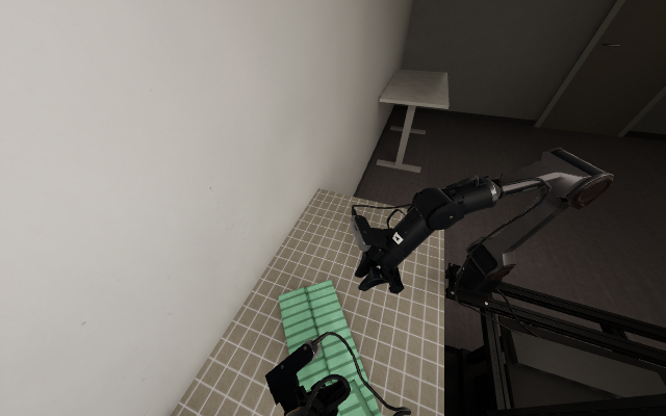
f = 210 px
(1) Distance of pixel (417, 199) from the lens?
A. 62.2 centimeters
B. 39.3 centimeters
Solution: B
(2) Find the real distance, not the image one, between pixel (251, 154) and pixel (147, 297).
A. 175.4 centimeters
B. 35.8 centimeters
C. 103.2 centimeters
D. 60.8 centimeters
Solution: B
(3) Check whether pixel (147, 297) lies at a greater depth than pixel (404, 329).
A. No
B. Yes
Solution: A
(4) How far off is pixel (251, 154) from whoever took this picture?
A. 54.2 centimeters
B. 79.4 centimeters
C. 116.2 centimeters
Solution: A
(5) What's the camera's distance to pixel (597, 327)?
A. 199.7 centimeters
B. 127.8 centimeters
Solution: B
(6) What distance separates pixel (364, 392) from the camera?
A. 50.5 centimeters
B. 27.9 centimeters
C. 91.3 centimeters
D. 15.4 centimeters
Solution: A
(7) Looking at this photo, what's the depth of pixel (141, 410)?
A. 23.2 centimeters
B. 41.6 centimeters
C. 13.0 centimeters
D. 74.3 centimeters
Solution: B
